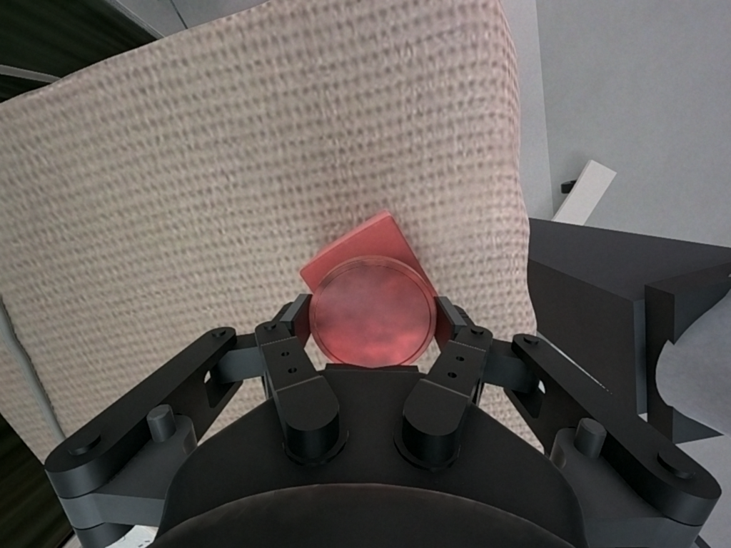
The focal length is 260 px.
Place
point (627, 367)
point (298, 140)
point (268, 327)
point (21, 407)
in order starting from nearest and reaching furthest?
point (268, 327)
point (298, 140)
point (627, 367)
point (21, 407)

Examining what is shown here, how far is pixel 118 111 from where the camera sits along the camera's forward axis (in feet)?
0.689

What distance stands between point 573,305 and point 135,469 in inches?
16.69

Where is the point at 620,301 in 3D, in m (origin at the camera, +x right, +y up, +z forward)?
(0.256, -0.028, 0.259)

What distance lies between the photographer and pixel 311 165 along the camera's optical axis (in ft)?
0.713

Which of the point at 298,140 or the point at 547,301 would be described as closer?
the point at 298,140

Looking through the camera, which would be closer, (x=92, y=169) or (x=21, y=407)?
(x=92, y=169)

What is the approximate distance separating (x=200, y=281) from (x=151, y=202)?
0.080 meters

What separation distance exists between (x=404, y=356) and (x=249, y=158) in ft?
0.655

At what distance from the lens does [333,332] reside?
5.76 inches

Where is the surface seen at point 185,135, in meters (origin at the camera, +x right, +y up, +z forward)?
(-0.148, 0.114, 0.214)

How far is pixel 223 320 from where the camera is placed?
263mm

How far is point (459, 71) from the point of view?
195 millimetres

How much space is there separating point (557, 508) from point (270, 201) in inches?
9.44

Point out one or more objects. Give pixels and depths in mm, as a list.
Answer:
- grey power strip cable (56, 426): 308 mm

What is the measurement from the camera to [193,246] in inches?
9.50

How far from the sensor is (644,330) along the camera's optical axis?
0.830 ft

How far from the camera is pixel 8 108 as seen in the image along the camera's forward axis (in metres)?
0.212
